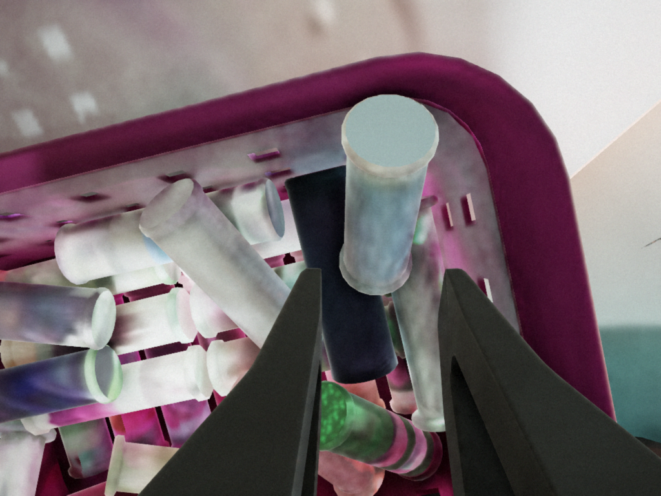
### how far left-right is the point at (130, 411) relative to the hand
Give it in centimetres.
left by 6.5 centimeters

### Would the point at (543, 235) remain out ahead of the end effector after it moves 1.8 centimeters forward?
nope

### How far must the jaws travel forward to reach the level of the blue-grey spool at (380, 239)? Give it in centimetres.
1.7 centimeters

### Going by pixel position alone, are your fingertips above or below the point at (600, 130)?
below

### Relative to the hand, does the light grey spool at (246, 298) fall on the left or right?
left

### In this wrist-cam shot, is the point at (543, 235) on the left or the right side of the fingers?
right

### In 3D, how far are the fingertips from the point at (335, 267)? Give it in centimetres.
4.2 centimeters

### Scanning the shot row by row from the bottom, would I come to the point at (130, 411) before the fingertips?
yep

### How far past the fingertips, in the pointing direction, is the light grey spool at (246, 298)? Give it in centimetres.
2.7 centimeters

